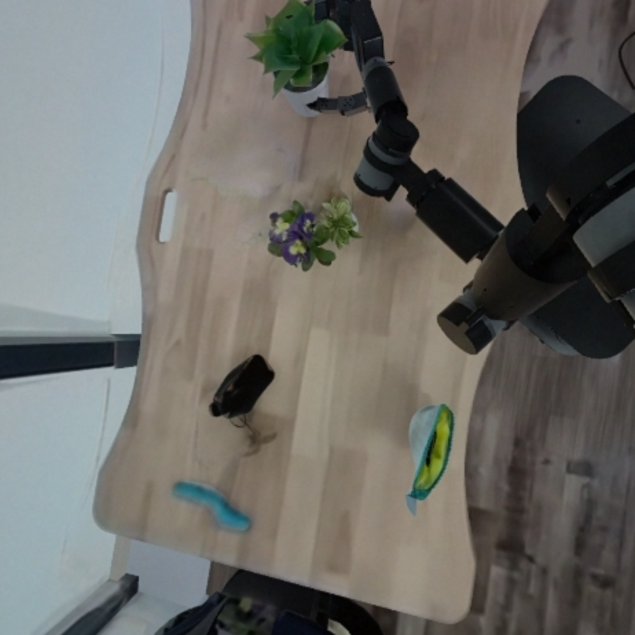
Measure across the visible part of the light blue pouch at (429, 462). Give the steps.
True span ≈ 15.2 cm
Edges: (428, 495), (433, 404)
Span in pixels = sqrt((433 - 428)^2 + (495 - 404)^2) = 91 px
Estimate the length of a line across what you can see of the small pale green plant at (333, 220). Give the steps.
True span ≈ 9.3 cm
Edges: (324, 202), (345, 245)
Span in pixels = sqrt((345 - 324)^2 + (245 - 202)^2) = 48 px
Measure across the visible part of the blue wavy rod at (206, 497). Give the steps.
True span ≈ 16.5 cm
Edges: (183, 481), (247, 527)
Span in pixels = sqrt((247 - 183)^2 + (527 - 481)^2) = 79 px
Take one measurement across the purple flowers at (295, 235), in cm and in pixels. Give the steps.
True span ≈ 13.7 cm
Edges: (269, 216), (331, 262)
Span in pixels = sqrt((331 - 269)^2 + (262 - 216)^2) = 77 px
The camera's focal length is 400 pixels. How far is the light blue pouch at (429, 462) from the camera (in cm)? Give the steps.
Depth = focal length * true span / span in pixels = 400 * 15.2 / 91 = 66.8 cm
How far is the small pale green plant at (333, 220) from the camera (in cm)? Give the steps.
Depth = focal length * true span / span in pixels = 400 * 9.3 / 48 = 77.5 cm
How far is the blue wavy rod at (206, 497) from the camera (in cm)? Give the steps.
Depth = focal length * true span / span in pixels = 400 * 16.5 / 79 = 83.5 cm
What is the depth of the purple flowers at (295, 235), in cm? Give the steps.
Depth = focal length * true span / span in pixels = 400 * 13.7 / 77 = 71.2 cm
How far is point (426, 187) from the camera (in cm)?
57.2
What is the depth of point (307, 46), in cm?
70.0
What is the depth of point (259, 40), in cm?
69.8
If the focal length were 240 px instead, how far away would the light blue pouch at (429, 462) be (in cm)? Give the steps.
Depth = focal length * true span / span in pixels = 240 * 15.2 / 91 = 40.1 cm
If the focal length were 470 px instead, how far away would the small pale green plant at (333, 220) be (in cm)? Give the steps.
Depth = focal length * true span / span in pixels = 470 * 9.3 / 48 = 91.1 cm
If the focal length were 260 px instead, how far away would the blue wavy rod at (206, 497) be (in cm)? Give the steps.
Depth = focal length * true span / span in pixels = 260 * 16.5 / 79 = 54.3 cm
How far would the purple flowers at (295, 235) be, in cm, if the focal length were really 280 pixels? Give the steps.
Depth = focal length * true span / span in pixels = 280 * 13.7 / 77 = 49.8 cm
